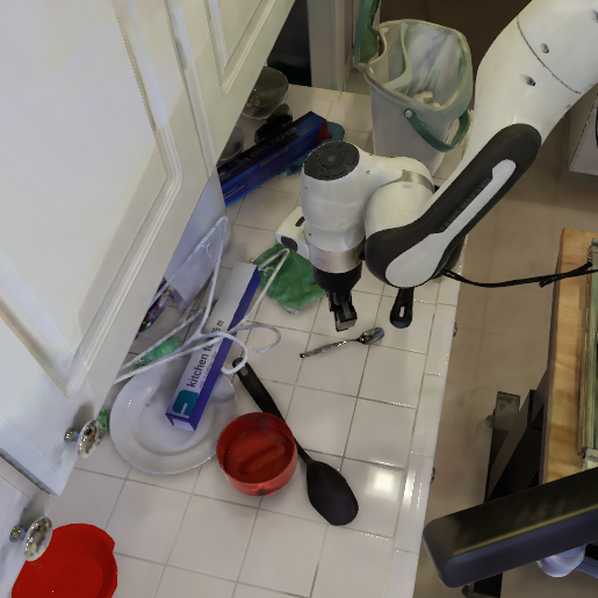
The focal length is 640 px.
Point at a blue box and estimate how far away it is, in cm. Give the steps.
Position in the image: (261, 159)
Opposite edges: (261, 140), (281, 171)
Size in the image = sqrt((281 - 261)^2 + (171 - 140)^2) = 37 px
True size: about 7.7 cm
Depth = focal length * true size / size in the image = 640 * 7.7 / 37 = 133.2 cm
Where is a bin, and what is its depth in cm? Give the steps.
Position in the image: (420, 70)
Opposite edges: (369, 85), (472, 85)
Size in the image = 472 - 369 = 103 px
True size: about 21.0 cm
Depth = focal length * true size / size in the image = 640 * 21.0 / 103 = 130.5 cm
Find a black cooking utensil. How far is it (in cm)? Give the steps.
Position in the image: (322, 485)
Opposite edges: (306, 453), (347, 524)
Size in the image = sqrt((347 - 306)^2 + (524 - 453)^2) = 82 px
True size: about 12.8 cm
Depth = focal length * true size / size in the image = 640 * 12.8 / 82 = 99.9 cm
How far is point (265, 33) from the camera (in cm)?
80.1
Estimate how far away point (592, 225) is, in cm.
253.2
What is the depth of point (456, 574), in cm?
37.3
